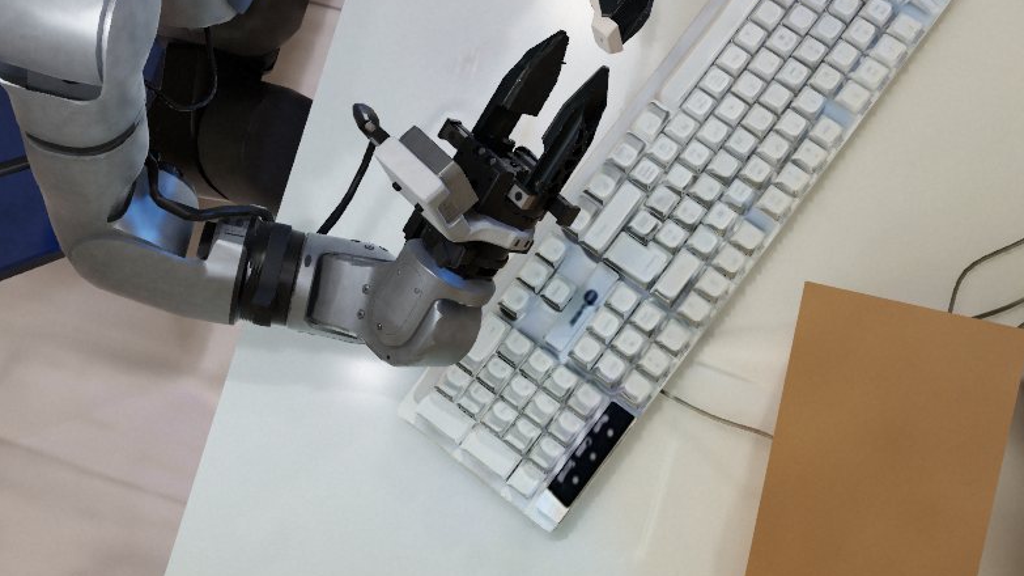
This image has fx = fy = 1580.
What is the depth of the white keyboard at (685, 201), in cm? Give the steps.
Actual size ~ 13.0 cm
Edges: (601, 138), (759, 257)
Size in the image = sqrt((759 - 601)**2 + (257 - 138)**2) = 198 px
Distance = focal length * actual size / size in the image = 1580 * 13.0 / 198 = 103.7 cm
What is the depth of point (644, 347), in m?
1.002
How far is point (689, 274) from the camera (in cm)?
100.1
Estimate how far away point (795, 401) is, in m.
0.856
